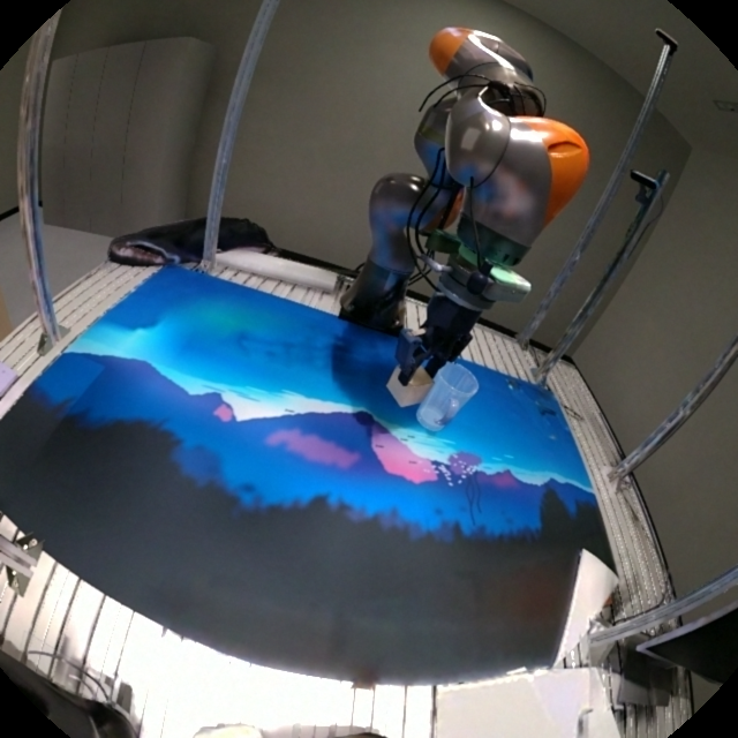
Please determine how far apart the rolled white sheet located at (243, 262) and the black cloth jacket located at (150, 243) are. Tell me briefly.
About 31.4 cm, straight-line.
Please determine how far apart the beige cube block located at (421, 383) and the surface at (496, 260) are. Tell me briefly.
About 23.6 cm, straight-line.
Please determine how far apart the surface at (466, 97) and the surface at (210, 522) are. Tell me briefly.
About 65.3 cm, straight-line.
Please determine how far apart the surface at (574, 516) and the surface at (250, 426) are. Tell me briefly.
About 72.8 cm, straight-line.
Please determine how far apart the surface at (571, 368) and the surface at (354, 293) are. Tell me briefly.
About 99.8 cm, straight-line.
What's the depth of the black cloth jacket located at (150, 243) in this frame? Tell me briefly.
78.8 cm from the camera.
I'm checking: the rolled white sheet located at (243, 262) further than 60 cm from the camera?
Yes.
